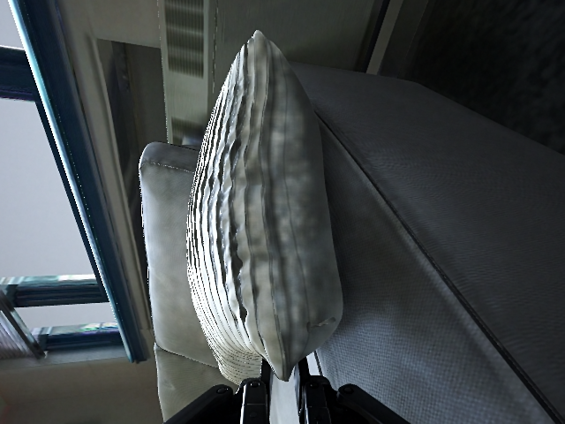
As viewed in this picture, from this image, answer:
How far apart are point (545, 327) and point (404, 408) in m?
0.10

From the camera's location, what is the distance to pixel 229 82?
1.140 ft

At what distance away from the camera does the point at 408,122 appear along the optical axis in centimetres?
42.1

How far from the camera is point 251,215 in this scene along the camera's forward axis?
0.707 feet

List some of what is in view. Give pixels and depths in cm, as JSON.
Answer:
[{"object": "small cream pillow", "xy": [240, 259], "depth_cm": 20.2}]

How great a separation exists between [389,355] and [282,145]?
7.84 inches

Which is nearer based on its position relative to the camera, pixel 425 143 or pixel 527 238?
pixel 527 238

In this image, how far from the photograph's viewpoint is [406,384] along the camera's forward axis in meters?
0.19

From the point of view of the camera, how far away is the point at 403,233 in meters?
0.21

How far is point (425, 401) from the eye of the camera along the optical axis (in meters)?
0.18

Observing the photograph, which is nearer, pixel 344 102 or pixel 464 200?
pixel 464 200

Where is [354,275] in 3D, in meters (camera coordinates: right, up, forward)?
(0.068, -0.059, 0.262)

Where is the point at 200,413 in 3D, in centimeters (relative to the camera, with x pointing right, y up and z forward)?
(-3.9, -9.5, 13.2)

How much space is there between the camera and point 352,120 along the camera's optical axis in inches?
14.55

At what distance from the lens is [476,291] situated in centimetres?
16.6

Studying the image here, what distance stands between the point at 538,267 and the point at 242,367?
27.1 centimetres

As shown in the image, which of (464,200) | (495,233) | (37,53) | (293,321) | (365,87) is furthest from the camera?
(37,53)

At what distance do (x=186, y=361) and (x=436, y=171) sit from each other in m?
1.29
